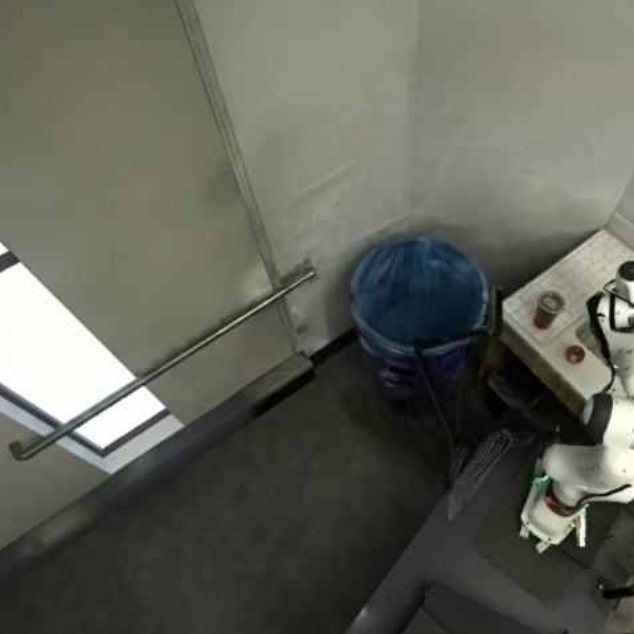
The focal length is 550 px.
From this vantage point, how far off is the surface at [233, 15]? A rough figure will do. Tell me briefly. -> Around 1.3 m.
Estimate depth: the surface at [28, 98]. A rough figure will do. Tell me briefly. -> Depth: 1.2 m.
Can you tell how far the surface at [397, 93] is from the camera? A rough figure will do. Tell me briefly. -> 1.9 m or so.
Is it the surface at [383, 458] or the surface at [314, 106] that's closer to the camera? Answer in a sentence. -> The surface at [314, 106] is nearer the lens.
